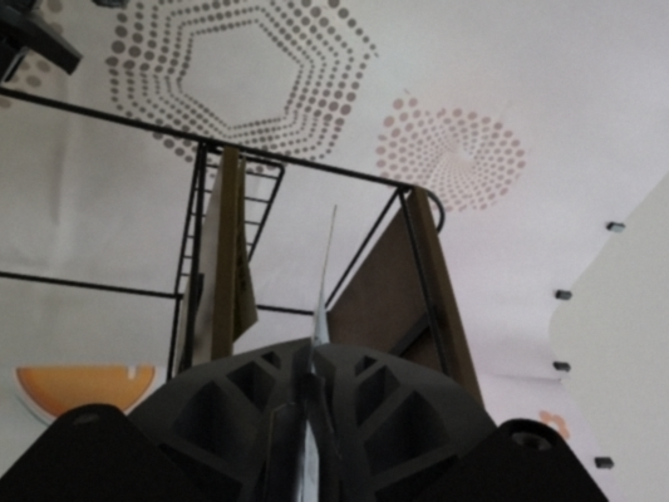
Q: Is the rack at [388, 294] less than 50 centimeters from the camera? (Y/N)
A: Y
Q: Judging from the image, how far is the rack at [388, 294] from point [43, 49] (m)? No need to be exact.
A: Approximately 0.30 meters
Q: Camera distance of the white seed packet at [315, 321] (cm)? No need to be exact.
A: Approximately 11 centimeters
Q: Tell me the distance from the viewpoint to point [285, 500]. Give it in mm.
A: Approximately 71 millimeters
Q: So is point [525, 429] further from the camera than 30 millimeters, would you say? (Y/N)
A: Y
